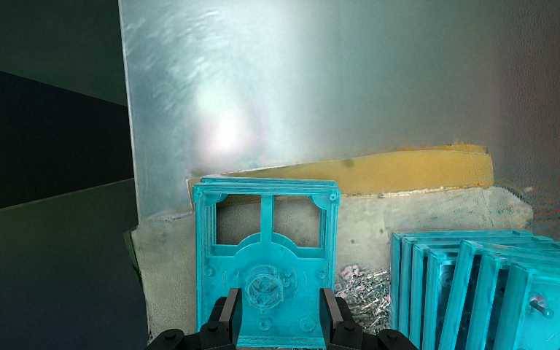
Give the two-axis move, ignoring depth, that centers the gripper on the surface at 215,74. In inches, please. Left 2.2 inches; up 6.0 inches.
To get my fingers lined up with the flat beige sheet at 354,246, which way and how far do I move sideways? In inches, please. Right 2.4 inches.
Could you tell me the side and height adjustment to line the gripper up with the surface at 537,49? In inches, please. Right 8.9 inches; up 6.9 inches.
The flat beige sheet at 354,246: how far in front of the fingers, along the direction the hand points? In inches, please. 2.9 inches.
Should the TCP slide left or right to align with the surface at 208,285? Left.
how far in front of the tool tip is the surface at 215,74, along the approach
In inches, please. 4.1 inches.
